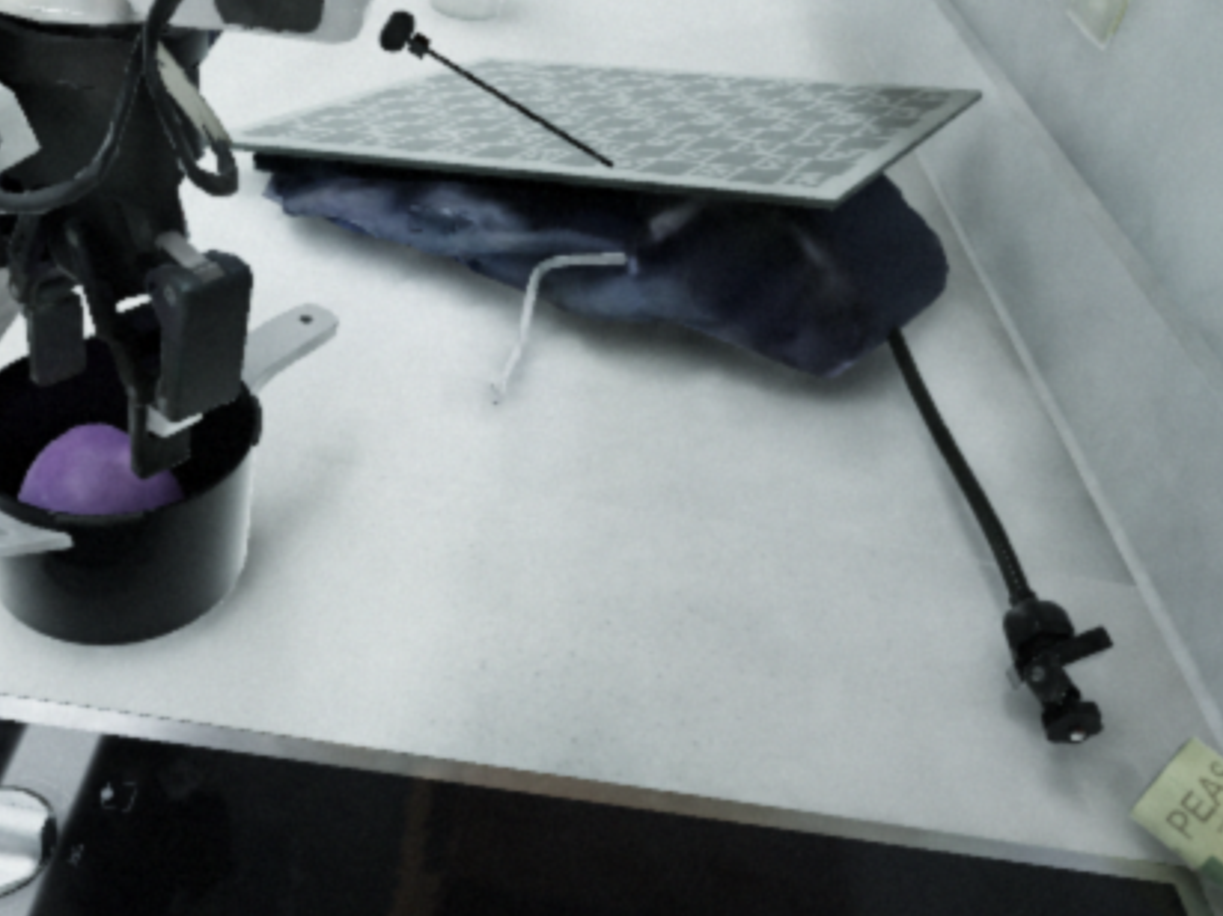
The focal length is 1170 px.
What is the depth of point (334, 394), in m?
0.629
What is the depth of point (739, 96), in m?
0.875
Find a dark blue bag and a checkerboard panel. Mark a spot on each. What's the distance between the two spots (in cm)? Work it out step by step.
Dark blue bag: pixel (715, 275), depth ≈ 65.6 cm
Checkerboard panel: pixel (730, 138), depth ≈ 76.6 cm
Gap in the image plane ≈ 10.2 cm
Depth gap = 76.6 - 65.6 = 11.0 cm
Total distance = √(gap in the image plane² + depth gap²) = √(10.2² + 11.0²) = 15.0 cm
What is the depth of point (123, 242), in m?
0.382
